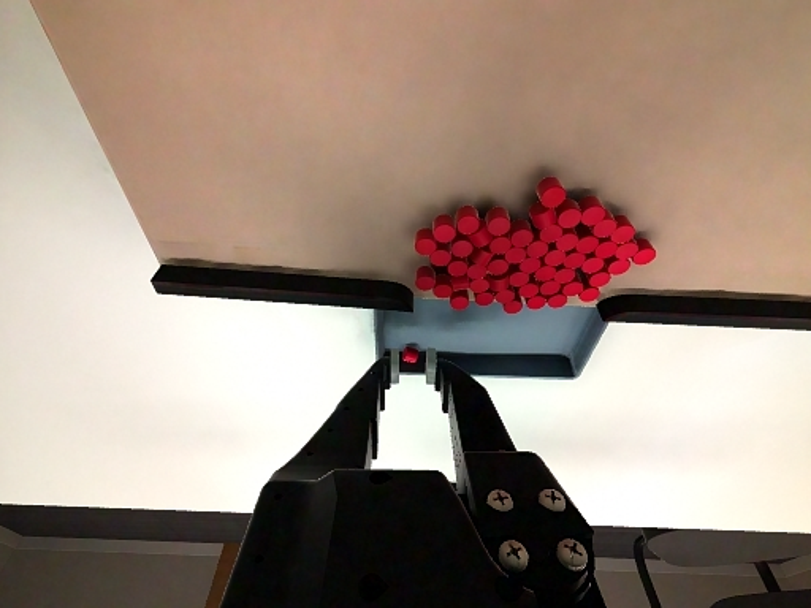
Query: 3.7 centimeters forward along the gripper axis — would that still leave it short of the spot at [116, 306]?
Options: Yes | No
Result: No
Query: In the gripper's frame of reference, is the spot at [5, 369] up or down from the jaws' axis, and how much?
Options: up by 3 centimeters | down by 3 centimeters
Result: down by 3 centimeters
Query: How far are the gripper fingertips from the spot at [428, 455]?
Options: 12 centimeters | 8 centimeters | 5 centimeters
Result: 12 centimeters
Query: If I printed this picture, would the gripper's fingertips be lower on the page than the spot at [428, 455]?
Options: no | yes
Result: no
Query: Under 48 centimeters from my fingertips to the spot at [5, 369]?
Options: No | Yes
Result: Yes
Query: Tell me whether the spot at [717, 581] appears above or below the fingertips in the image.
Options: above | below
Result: below
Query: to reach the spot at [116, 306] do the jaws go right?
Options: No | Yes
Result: No
